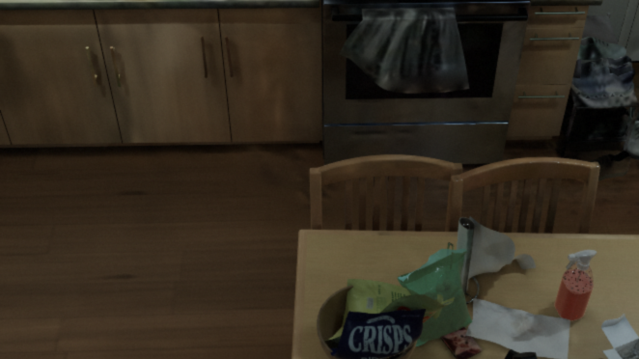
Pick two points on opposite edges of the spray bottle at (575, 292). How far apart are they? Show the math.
Physical size ≈ 8.7 cm
Opposite edges: (558, 286), (590, 297)
Size in the image = √((590 - 558)² + (297 - 286)²) = 34 px
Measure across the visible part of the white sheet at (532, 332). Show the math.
Physical size ≈ 26.4 cm
Opposite edges: (472, 319), (568, 341)
Size in the image = √((568 - 472)² + (341 - 319)²) = 98 px
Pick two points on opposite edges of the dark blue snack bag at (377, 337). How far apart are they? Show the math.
Physical size ≈ 19.9 cm
Opposite edges: (340, 338), (420, 336)
Size in the image = √((420 - 340)² + (338 - 336)²) = 80 px
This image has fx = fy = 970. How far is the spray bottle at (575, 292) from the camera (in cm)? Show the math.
Distance = focal length · physical size / size in the image = 970 · 8.7 / 34 = 248.2 cm
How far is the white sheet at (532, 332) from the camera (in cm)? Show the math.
Distance = focal length · physical size / size in the image = 970 · 26.4 / 98 = 261.3 cm
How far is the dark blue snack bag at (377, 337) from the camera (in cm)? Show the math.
Distance = focal length · physical size / size in the image = 970 · 19.9 / 80 = 241.3 cm
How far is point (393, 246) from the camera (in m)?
2.827
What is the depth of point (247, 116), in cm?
395.8
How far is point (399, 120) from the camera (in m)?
3.886
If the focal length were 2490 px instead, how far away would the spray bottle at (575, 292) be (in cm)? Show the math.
Distance = focal length · physical size / size in the image = 2490 · 8.7 / 34 = 637.1 cm
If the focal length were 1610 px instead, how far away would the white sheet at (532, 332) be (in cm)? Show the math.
Distance = focal length · physical size / size in the image = 1610 · 26.4 / 98 = 433.7 cm
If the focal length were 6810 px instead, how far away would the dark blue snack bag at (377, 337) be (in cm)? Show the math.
Distance = focal length · physical size / size in the image = 6810 · 19.9 / 80 = 1694.0 cm
